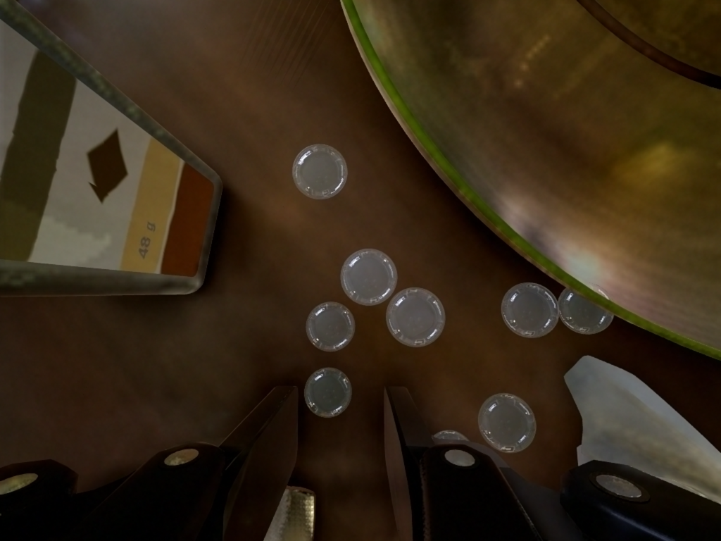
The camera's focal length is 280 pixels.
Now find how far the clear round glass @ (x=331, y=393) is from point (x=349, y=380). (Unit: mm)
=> Somewhere around 9 mm.
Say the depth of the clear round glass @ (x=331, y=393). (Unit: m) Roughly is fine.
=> It's about 0.08 m away.
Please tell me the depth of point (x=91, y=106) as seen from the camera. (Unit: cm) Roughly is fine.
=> Somewhere near 5 cm.
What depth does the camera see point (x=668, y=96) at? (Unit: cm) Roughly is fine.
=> Roughly 8 cm from the viewpoint.
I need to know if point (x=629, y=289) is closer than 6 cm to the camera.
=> Nope
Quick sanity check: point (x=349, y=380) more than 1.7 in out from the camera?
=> Yep
